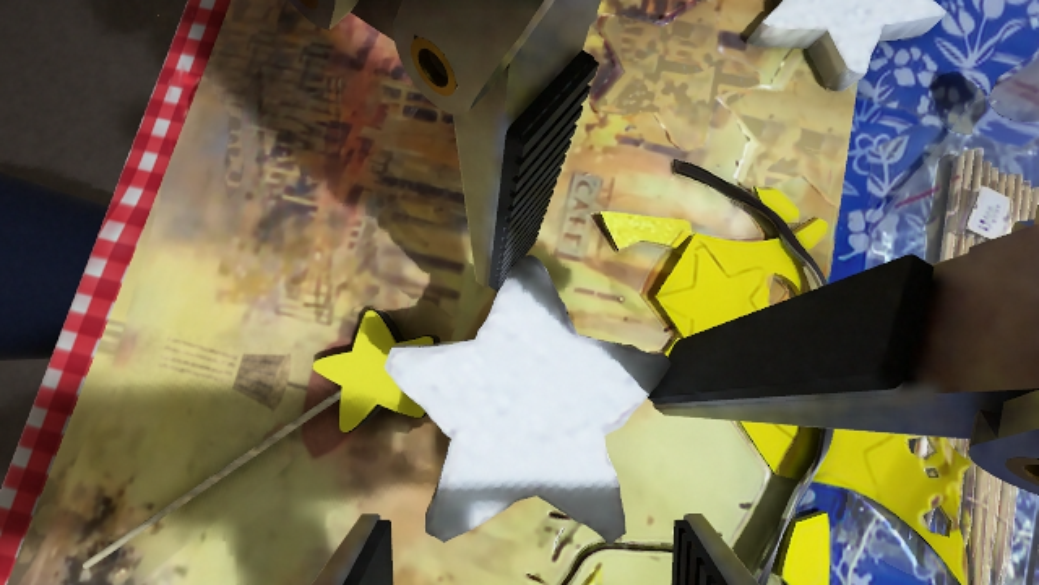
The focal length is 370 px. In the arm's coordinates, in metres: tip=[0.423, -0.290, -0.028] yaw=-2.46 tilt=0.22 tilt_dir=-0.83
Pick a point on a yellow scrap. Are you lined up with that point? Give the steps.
Yellow scrap: pixel (771, 199)
Going straight down, the gripper lands at: (528, 452)
Gap right in the image ≈ 0.114 m
Gap up in the image ≈ 0.114 m
Image right, in the arm's axes = (cos(yaw), sin(yaw)) = (cos(-2.46), sin(-2.46)) = (-0.777, -0.630)
Image up, in the arm's axes = (-sin(yaw), cos(yaw)) = (0.630, -0.777)
Move = gap right * image right + gap up * image up = 0.114 * (-0.777, -0.630) + 0.114 * (0.630, -0.777) = (-0.017, -0.160) m
New position = tip + move = (0.423, -0.290) + (-0.017, -0.160) = (0.406, -0.450) m
Distance to move = sqrt((-0.017)^2 + (-0.160)^2) = 0.161 m
Lined up (within 0.02 m)? 0.161 >= 0.02, so no
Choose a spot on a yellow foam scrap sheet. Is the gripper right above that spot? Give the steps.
Yellow foam scrap sheet: pixel (896, 475)
Going straight down, the gripper lands at: (528, 452)
Gap right in the image ≈ 0.151 m
Gap up in the image ≈ -0.007 m
Image right, in the arm's axes = (cos(yaw), sin(yaw)) = (cos(-2.46), sin(-2.46)) = (-0.777, -0.630)
Image up, in the arm's axes = (-sin(yaw), cos(yaw)) = (0.630, -0.777)
Move = gap right * image right + gap up * image up = 0.151 * (-0.777, -0.630) + (-0.007) * (0.630, -0.777) = (-0.122, -0.090) m
New position = tip + move = (0.423, -0.290) + (-0.122, -0.090) = (0.301, -0.380) m
Distance to move = sqrt((-0.122)^2 + (-0.090)^2) = 0.152 m
Lined up (within 0.02 m)? 0.152 >= 0.02, so no
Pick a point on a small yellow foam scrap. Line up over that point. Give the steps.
Small yellow foam scrap: pixel (664, 234)
Going straight down, the gripper lands at: (528, 452)
Gap right in the image ≈ 0.063 m
Gap up in the image ≈ 0.097 m
Image right, in the arm's axes = (cos(yaw), sin(yaw)) = (cos(-2.46), sin(-2.46)) = (-0.777, -0.630)
Image up, in the arm's axes = (-sin(yaw), cos(yaw)) = (0.630, -0.777)
Move = gap right * image right + gap up * image up = 0.063 * (-0.777, -0.630) + 0.097 * (0.630, -0.777) = (0.012, -0.115) m
New position = tip + move = (0.423, -0.290) + (0.012, -0.115) = (0.435, -0.405) m
Distance to move = sqrt(0.012^2 + (-0.115)^2) = 0.116 m
Lined up to begin with (within 0.02 m)? 0.116 >= 0.02, so no
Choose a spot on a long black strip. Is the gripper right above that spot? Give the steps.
Long black strip: pixel (692, 173)
Going straight down, the gripper lands at: (528, 452)
Gap right in the image ≈ 0.078 m
Gap up in the image ≈ 0.128 m
Image right, in the arm's axes = (cos(yaw), sin(yaw)) = (cos(-2.46), sin(-2.46)) = (-0.777, -0.630)
Image up, in the arm's axes = (-sin(yaw), cos(yaw)) = (0.630, -0.777)
Move = gap right * image right + gap up * image up = 0.078 * (-0.777, -0.630) + 0.128 * (0.630, -0.777) = (0.020, -0.149) m
New position = tip + move = (0.423, -0.290) + (0.020, -0.149) = (0.443, -0.439) m
Distance to move = sqrt(0.020^2 + (-0.149)^2) = 0.150 m
Lined up (within 0.02 m)? 0.150 >= 0.02, so no
